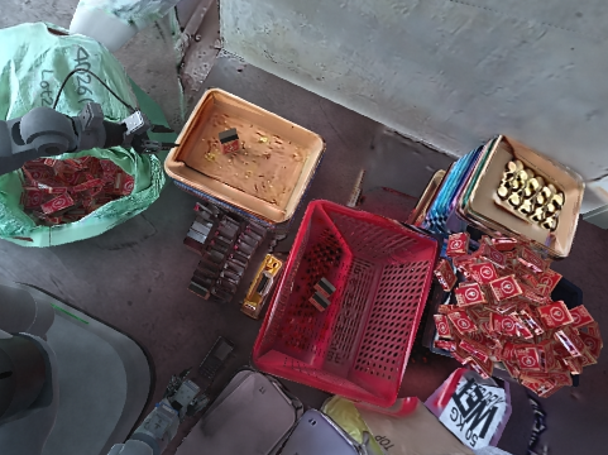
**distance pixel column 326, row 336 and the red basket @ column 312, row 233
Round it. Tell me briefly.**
~1 foot

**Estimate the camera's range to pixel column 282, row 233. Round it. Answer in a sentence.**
The camera is 4 feet from pixel column 282, row 233.

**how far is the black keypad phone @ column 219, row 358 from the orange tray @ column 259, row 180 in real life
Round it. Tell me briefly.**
Approximately 2 feet.

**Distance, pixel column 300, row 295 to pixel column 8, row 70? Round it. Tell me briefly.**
~3 feet

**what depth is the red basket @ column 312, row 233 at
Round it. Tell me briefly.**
4 feet.

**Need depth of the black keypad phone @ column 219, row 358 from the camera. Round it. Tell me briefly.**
Depth: 4 feet.

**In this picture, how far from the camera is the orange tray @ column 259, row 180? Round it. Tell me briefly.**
Depth: 4 feet.

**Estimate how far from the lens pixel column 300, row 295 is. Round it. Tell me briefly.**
4 feet.

